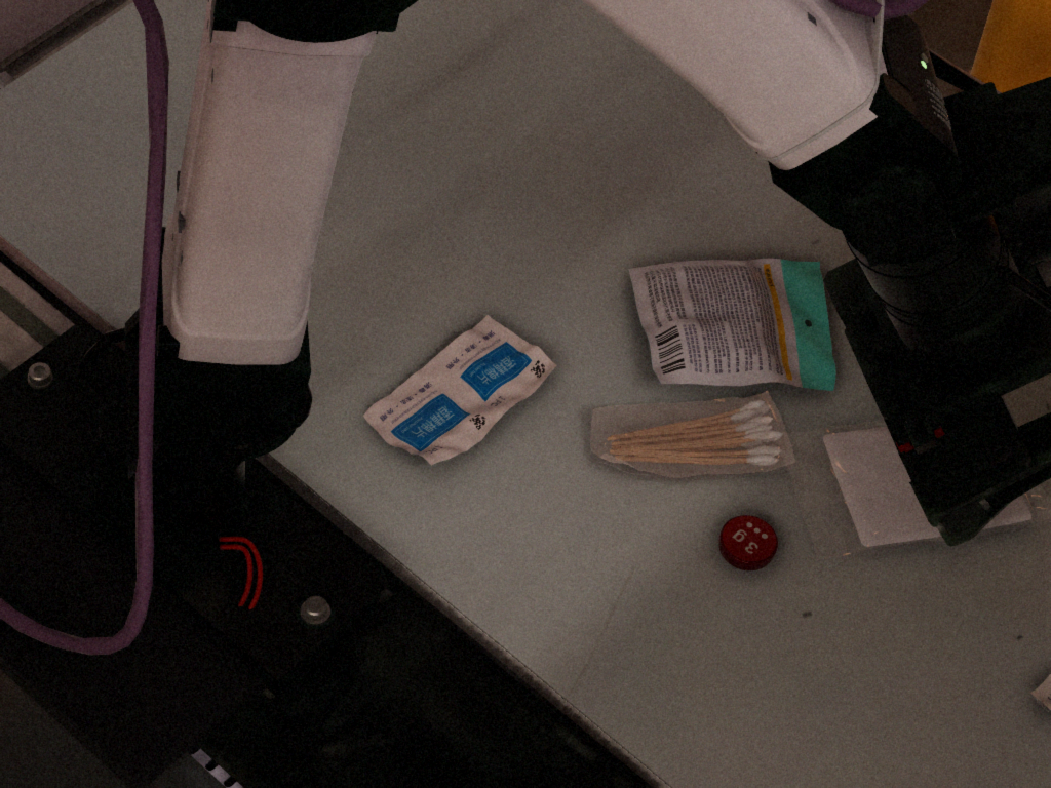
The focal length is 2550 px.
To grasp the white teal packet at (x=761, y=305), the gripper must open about 0.1 m.
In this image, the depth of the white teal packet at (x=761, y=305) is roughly 1.2 m.
